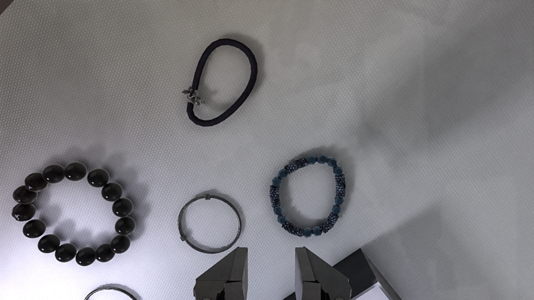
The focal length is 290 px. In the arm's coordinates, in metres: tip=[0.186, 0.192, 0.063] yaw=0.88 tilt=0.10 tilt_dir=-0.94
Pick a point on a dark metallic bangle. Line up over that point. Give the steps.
Dark metallic bangle: pixel (186, 205)
Going straight down, the gripper lands at: (272, 222)
Error right in the image ≈ -0.067 m
Error up in the image ≈ 0.016 m
Image right, in the arm's axes = (cos(yaw), sin(yaw)) = (cos(0.88), sin(0.88)) = (0.637, 0.771)
Image up, in the arm's axes = (-sin(yaw), cos(yaw)) = (-0.771, 0.637)
Move = error right * image right + error up * image up = -0.067 * (0.637, 0.771) + 0.016 * (-0.771, 0.637) = (-0.055, -0.041) m
New position = tip + move = (0.186, 0.192) + (-0.055, -0.041) = (0.131, 0.151) m
Length of the move = sqrt((-0.055)^2 + (-0.041)^2) = 0.069 m
Lined up before moving (within 0.02 m)? 0.069 >= 0.02, so no
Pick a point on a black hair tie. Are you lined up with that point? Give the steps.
Black hair tie: pixel (195, 119)
Going straight down, the gripper lands at: (272, 222)
Error right in the image ≈ -0.055 m
Error up in the image ≈ 0.084 m
Image right, in the arm's axes = (cos(yaw), sin(yaw)) = (cos(0.88), sin(0.88)) = (0.637, 0.771)
Image up, in the arm's axes = (-sin(yaw), cos(yaw)) = (-0.771, 0.637)
Move = error right * image right + error up * image up = -0.055 * (0.637, 0.771) + 0.084 * (-0.771, 0.637) = (-0.100, 0.011) m
New position = tip + move = (0.186, 0.192) + (-0.100, 0.011) = (0.086, 0.203) m
Length of the move = sqrt((-0.100)^2 + 0.011^2) = 0.101 m
Lined up (within 0.02 m)? 0.101 >= 0.02, so no
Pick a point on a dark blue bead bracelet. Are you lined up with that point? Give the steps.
Dark blue bead bracelet: pixel (336, 168)
Going straight down, the gripper lands at: (272, 222)
Error right in the image ≈ 0.047 m
Error up in the image ≈ 0.048 m
Image right, in the arm's axes = (cos(yaw), sin(yaw)) = (cos(0.88), sin(0.88)) = (0.637, 0.771)
Image up, in the arm's axes = (-sin(yaw), cos(yaw)) = (-0.771, 0.637)
Move = error right * image right + error up * image up = 0.047 * (0.637, 0.771) + 0.048 * (-0.771, 0.637) = (-0.007, 0.067) m
New position = tip + move = (0.186, 0.192) + (-0.007, 0.067) = (0.179, 0.259) m
Length of the move = sqrt((-0.007)^2 + 0.067^2) = 0.067 m
Lined up (within 0.02 m)? 0.067 >= 0.02, so no
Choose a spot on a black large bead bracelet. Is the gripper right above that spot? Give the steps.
Black large bead bracelet: pixel (118, 206)
Going straight down, the gripper lands at: (272, 222)
Error right in the image ≈ -0.116 m
Error up in the image ≈ 0.018 m
Image right, in the arm's axes = (cos(yaw), sin(yaw)) = (cos(0.88), sin(0.88)) = (0.637, 0.771)
Image up, in the arm's axes = (-sin(yaw), cos(yaw)) = (-0.771, 0.637)
Move = error right * image right + error up * image up = -0.116 * (0.637, 0.771) + 0.018 * (-0.771, 0.637) = (-0.088, -0.078) m
New position = tip + move = (0.186, 0.192) + (-0.088, -0.078) = (0.098, 0.114) m
Length of the move = sqrt((-0.088)^2 + (-0.078)^2) = 0.118 m
Lined up (within 0.02 m)? 0.118 >= 0.02, so no
